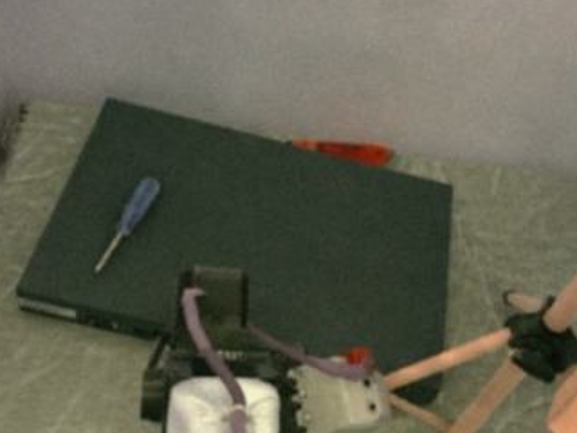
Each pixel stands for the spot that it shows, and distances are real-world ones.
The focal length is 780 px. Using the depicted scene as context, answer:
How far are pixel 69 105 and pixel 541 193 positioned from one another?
634 millimetres

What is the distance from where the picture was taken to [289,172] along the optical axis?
93.7 centimetres

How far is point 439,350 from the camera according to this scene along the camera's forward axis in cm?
81.7

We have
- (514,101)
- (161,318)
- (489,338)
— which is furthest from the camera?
(514,101)

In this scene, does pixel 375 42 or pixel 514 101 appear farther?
pixel 514 101

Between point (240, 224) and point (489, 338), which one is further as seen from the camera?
point (240, 224)

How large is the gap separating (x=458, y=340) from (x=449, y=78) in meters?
0.331

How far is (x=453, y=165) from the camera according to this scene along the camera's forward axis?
105.9 cm

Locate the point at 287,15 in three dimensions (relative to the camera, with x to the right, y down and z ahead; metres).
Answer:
(-0.001, -0.234, 0.919)

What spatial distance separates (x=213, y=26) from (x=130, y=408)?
1.472 ft

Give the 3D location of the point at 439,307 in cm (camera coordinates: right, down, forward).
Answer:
(16.6, 10.0, 85.2)

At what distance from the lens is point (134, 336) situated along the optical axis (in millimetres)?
813

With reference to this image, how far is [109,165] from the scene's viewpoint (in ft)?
2.942

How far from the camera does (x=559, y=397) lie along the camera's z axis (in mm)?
333

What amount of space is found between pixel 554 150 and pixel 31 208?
68.5 centimetres

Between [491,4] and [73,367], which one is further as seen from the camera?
[491,4]

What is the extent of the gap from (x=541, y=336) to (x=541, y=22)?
466 mm

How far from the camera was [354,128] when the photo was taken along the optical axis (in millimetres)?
1049

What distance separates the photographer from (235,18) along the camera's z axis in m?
0.924

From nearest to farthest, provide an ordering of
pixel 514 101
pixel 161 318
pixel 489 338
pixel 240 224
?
pixel 489 338, pixel 161 318, pixel 240 224, pixel 514 101

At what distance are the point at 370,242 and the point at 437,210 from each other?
4.17 inches

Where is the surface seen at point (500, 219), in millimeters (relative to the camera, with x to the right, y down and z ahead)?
(277, 3, 1012)

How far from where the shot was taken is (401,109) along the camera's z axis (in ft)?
3.354
